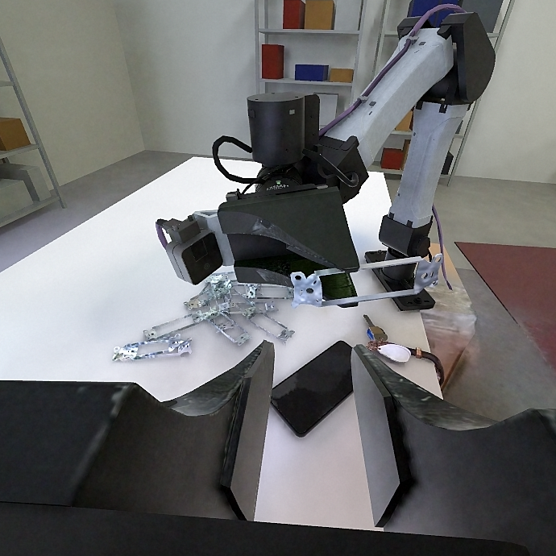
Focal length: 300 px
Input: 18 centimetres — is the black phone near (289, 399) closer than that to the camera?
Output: no
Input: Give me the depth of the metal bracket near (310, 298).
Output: 21.8 centimetres
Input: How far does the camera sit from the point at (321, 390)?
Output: 44.0 centimetres
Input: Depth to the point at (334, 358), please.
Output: 48.5 centimetres
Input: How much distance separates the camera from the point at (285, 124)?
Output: 28.4 centimetres
